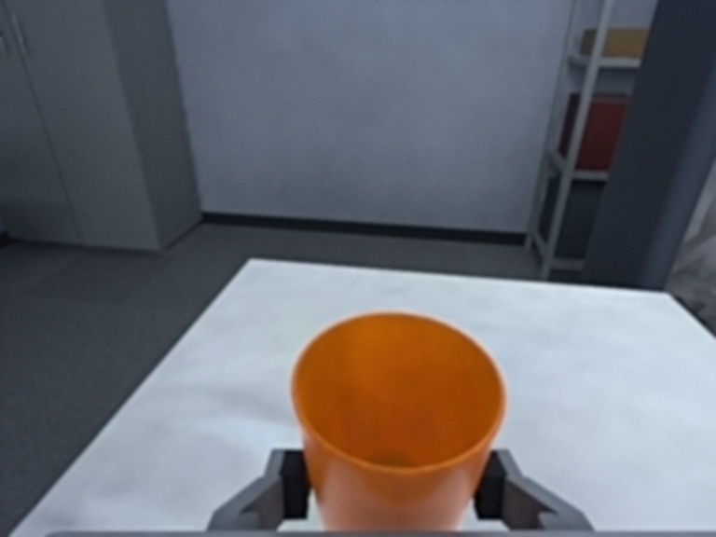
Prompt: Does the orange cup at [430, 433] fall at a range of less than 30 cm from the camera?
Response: yes

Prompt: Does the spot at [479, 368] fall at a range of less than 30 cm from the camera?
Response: yes

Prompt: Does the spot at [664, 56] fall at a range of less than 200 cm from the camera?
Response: yes

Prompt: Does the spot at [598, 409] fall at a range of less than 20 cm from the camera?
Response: no

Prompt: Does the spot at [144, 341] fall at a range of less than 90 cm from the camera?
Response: no

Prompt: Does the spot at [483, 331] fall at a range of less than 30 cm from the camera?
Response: no

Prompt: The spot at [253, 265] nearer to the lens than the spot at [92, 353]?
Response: yes

